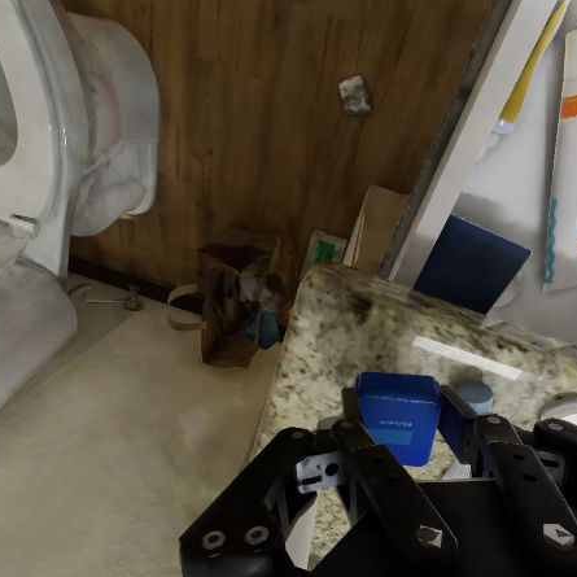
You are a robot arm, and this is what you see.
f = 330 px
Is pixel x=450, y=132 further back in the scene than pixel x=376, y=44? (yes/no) No
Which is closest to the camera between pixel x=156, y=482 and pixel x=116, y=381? pixel x=156, y=482
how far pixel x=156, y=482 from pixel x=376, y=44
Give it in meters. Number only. 1.047
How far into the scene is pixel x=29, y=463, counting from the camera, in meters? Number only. 0.588
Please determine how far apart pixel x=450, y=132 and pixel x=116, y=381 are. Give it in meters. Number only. 0.845
